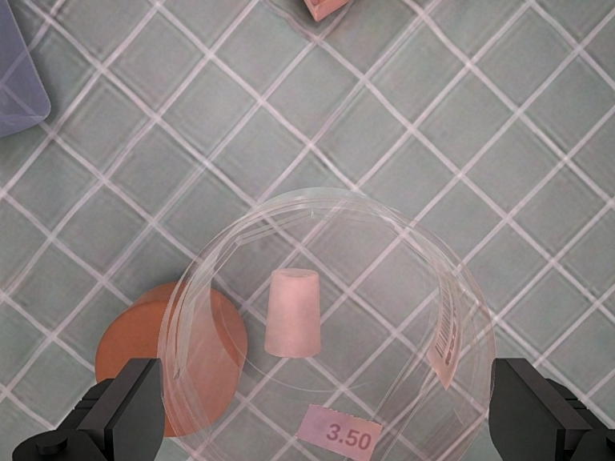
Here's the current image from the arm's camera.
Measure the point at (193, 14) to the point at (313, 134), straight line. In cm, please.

9.4

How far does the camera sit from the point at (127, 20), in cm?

31.8

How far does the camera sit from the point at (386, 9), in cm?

31.8

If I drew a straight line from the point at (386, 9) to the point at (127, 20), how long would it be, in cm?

14.5

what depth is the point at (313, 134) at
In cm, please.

32.8

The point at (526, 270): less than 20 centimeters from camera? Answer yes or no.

No.

